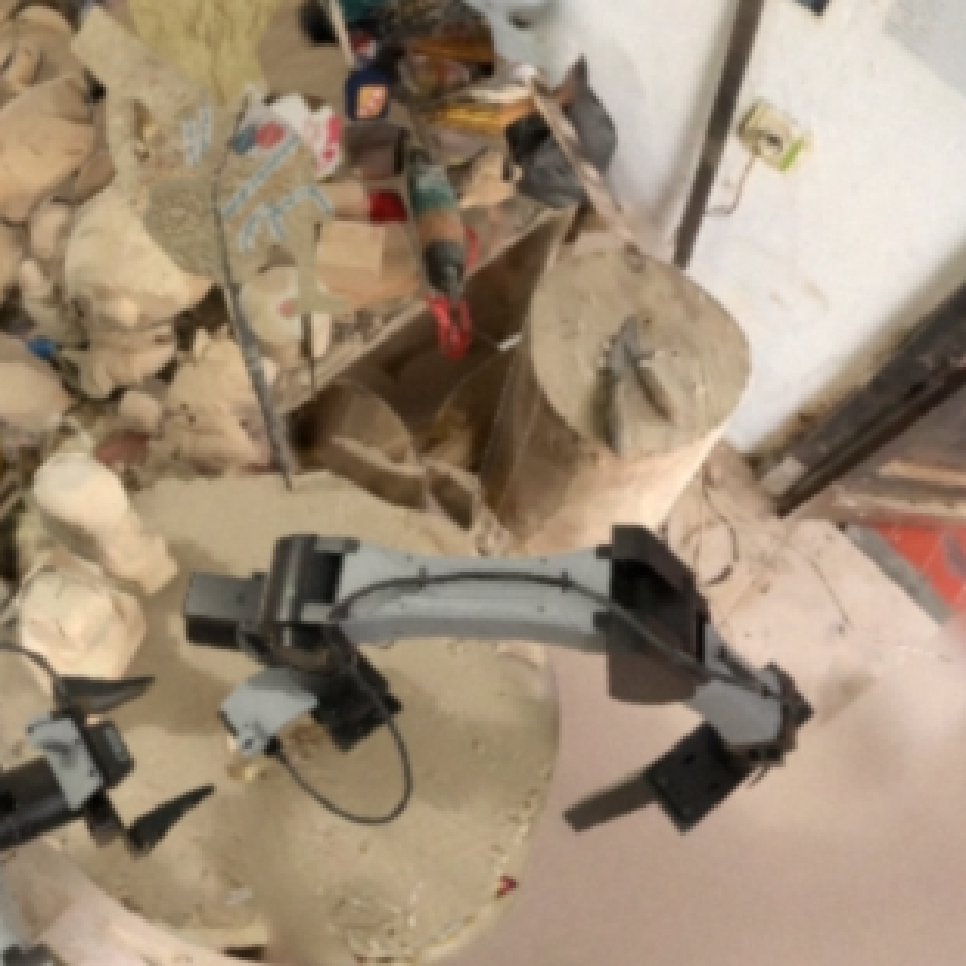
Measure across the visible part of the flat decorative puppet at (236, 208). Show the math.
True size ≈ 15.9 cm
Edge pixels: (143, 226), (323, 192)
Apparent size = √((323 - 143)² + (226 - 192)²) = 183 px
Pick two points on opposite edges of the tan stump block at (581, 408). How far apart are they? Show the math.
True size ≈ 30.5 cm
Edge pixels: (506, 386), (712, 447)
Apparent size = √((712 - 506)² + (447 - 386)²) = 215 px
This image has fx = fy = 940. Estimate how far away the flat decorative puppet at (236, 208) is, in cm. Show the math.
Distance from the camera = focal length × true size / apparent size = 940 × 15.9 / 183 = 81.7 cm
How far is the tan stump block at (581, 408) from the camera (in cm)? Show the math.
Distance from the camera = focal length × true size / apparent size = 940 × 30.5 / 215 = 133.3 cm
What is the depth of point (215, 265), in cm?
80.4
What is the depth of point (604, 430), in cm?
117.4
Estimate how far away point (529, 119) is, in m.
1.229
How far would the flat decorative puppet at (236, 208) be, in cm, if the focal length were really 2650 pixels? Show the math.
Distance from the camera = focal length × true size / apparent size = 2650 × 15.9 / 183 = 230.2 cm
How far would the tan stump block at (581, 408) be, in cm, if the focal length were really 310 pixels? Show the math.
Distance from the camera = focal length × true size / apparent size = 310 × 30.5 / 215 = 44.0 cm
